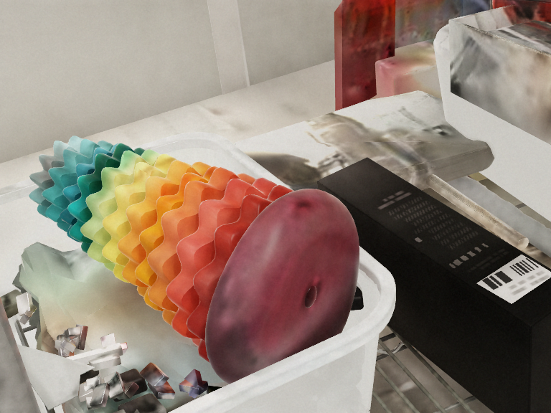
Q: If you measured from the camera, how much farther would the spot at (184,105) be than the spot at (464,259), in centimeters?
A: It's 82.3 cm farther away.
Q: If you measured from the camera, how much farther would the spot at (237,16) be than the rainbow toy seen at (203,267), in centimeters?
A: It's 90.1 cm farther away.
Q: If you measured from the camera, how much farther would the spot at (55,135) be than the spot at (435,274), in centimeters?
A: It's 72.7 cm farther away.
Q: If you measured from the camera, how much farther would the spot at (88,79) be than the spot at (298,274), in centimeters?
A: It's 83.7 cm farther away.
